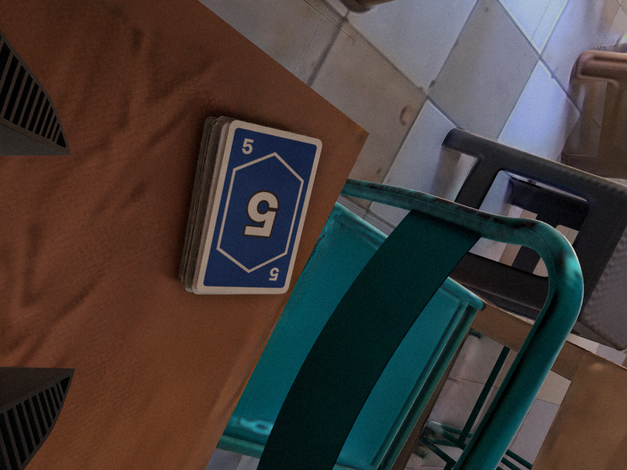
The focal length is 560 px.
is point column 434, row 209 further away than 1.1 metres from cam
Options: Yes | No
No
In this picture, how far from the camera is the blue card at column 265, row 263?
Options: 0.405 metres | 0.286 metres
0.286 metres
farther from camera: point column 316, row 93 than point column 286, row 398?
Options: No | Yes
No
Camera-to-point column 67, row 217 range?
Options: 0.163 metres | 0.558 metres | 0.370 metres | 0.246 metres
0.246 metres
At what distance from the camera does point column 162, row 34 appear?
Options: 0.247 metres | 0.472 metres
0.247 metres
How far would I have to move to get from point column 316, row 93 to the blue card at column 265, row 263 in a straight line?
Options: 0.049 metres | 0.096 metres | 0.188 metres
0.096 metres
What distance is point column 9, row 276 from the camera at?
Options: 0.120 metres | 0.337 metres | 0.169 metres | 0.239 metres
0.239 metres
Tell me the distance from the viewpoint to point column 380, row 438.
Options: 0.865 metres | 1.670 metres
0.865 metres
